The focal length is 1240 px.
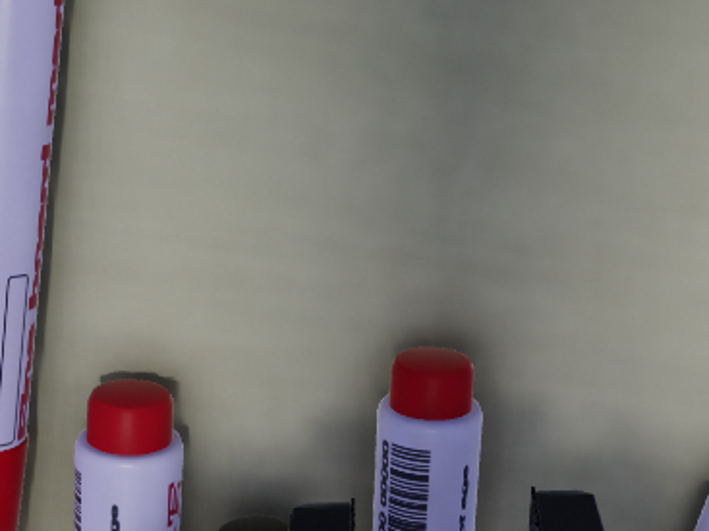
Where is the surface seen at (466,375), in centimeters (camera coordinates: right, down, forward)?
(1.8, 1.7, 19.3)

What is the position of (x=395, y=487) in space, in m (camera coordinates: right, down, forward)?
(0.006, 0.035, 0.196)

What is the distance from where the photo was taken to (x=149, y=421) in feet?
0.640

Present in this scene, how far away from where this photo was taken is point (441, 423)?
0.629 ft

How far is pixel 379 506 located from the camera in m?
0.200

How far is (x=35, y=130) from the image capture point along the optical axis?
185mm

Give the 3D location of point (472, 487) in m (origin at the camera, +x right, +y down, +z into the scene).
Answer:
(0.019, 0.036, 0.198)

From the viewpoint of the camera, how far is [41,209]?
191 mm

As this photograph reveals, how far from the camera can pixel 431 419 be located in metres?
0.192

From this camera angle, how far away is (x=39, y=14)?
7.06 inches

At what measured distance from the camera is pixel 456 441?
19.2cm

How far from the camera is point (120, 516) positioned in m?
0.196
